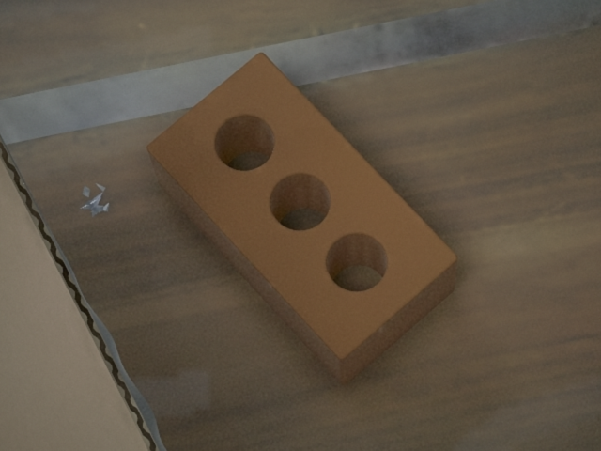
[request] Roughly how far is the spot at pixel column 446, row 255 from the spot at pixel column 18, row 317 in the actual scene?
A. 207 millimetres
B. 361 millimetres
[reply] A
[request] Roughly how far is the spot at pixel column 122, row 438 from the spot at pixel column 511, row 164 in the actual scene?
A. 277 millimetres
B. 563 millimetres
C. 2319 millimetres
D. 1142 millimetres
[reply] A
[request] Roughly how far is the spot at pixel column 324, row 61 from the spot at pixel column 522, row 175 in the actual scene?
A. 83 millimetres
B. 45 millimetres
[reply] A
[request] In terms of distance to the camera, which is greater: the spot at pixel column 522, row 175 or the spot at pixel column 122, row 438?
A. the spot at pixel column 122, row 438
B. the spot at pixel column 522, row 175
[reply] B
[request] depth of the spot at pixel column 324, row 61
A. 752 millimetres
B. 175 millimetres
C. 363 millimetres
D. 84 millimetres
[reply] A
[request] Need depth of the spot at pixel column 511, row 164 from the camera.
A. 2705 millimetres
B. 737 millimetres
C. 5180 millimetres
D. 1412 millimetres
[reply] B
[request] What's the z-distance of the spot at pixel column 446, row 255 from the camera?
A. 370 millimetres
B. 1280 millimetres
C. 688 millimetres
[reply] C
